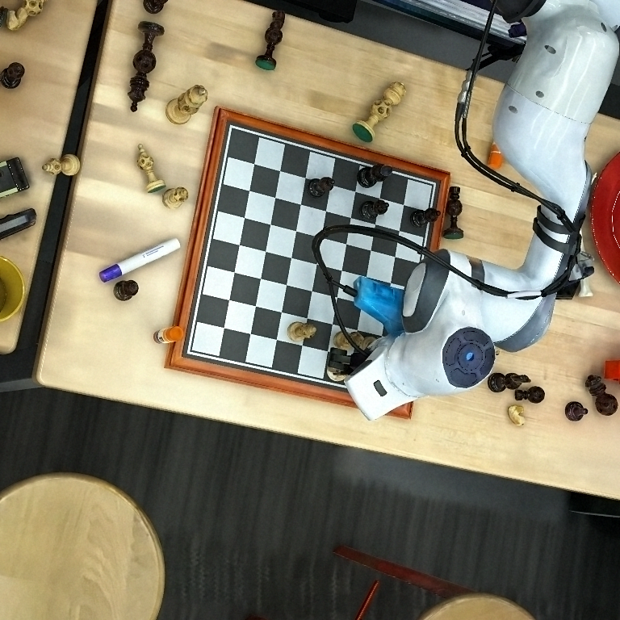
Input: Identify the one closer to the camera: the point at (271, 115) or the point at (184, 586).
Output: The point at (271, 115).
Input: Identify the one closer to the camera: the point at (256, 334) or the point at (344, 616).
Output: The point at (256, 334).
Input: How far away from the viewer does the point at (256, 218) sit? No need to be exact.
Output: 6 feet.
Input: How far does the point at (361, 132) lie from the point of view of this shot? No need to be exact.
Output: 7 feet.
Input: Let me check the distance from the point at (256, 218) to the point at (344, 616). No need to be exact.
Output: 4 feet.
